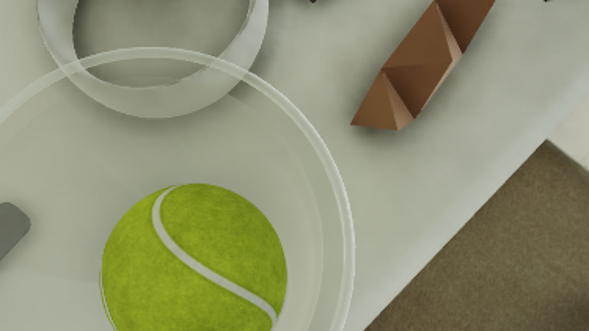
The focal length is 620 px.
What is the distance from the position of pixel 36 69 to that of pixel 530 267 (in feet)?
4.43

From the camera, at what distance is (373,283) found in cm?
23.5

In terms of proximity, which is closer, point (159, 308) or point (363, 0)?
point (159, 308)

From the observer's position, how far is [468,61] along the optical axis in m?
0.26

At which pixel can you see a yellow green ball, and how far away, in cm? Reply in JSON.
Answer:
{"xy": [217, 251], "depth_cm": 17.5}

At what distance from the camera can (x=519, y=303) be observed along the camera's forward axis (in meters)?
1.40

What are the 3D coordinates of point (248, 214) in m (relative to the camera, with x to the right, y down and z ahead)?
(-0.014, 0.015, 0.190)

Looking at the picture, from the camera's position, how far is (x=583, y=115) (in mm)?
1499

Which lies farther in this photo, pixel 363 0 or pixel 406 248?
pixel 363 0

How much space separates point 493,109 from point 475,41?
0.097 feet

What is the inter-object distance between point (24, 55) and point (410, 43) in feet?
0.54

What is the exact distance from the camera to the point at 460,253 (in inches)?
56.38

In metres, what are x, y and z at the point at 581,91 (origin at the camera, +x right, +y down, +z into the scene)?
(0.113, -0.029, 0.255)

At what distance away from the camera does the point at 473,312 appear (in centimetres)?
139.7

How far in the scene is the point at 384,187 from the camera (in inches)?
9.61

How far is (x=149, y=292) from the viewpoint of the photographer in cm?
17.1

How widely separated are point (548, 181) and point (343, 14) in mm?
1336

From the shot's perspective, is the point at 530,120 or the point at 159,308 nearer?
the point at 159,308
